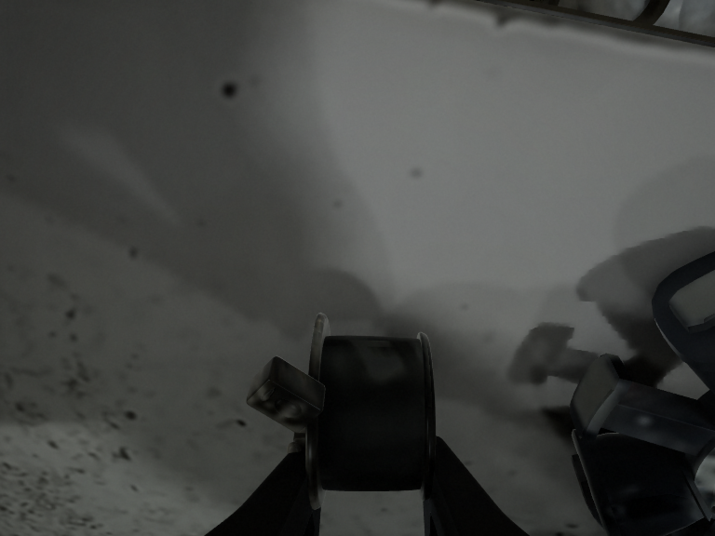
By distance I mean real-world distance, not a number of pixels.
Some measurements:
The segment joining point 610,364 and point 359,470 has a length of 5.8 cm.
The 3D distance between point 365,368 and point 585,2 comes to 69.9 cm.
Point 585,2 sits 65.4 cm from the camera.
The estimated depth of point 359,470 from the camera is 9.5 cm.
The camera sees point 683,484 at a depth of 12.1 cm.
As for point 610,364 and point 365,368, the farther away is point 610,364.
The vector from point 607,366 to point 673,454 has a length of 3.0 cm.
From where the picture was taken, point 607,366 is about 11.7 cm away.
